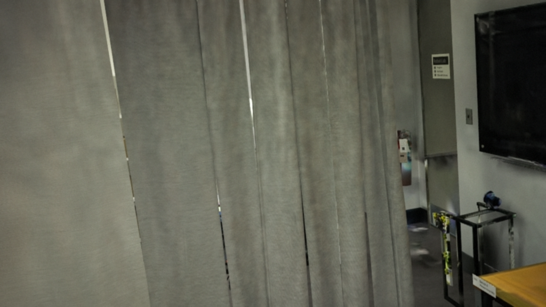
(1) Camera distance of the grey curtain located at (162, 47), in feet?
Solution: 6.1
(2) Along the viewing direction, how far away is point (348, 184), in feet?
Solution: 6.9
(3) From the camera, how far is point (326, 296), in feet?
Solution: 7.1
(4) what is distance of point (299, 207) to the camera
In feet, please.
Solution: 6.8
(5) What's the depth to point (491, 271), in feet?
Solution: 12.4
